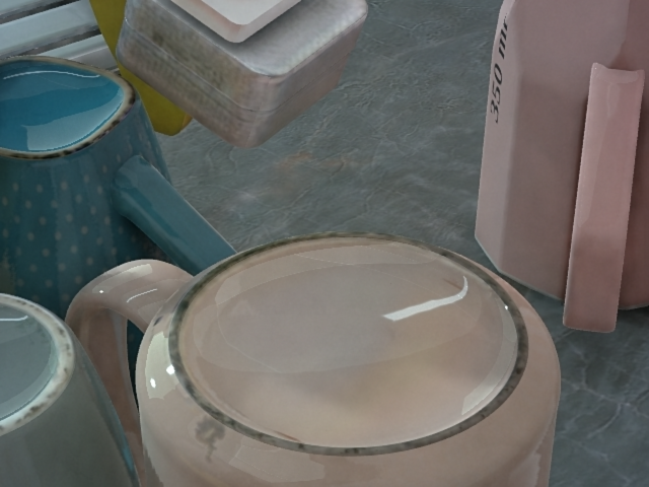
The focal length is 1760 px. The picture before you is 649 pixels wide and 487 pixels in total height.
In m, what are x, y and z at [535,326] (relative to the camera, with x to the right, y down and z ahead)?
(0.043, 0.017, 0.362)

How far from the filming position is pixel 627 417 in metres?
0.510

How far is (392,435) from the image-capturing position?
337mm

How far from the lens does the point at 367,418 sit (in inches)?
13.52

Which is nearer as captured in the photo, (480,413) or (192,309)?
(480,413)

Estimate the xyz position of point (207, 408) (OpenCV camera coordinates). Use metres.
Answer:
(-0.022, 0.032, 0.337)

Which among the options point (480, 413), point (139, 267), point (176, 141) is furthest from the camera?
point (176, 141)

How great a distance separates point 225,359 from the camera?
1.169 ft

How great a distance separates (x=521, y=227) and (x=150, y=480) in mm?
220

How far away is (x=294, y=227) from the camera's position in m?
0.587

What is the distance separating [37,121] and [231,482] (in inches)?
6.13

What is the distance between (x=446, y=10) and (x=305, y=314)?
362 mm

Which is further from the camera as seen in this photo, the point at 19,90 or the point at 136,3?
the point at 19,90

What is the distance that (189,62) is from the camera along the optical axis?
38.0 cm

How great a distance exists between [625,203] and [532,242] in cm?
5.7

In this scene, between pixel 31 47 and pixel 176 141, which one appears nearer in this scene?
pixel 176 141

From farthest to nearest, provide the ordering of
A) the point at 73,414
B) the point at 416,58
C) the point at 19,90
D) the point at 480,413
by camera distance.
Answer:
the point at 416,58 → the point at 19,90 → the point at 73,414 → the point at 480,413

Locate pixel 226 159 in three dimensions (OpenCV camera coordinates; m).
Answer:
(-0.034, -0.029, 0.621)

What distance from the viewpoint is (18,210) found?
1.432 feet

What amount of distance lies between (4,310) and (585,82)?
20.2cm

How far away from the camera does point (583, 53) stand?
0.510m

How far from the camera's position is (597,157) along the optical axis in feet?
1.642

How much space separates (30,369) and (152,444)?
0.123 ft
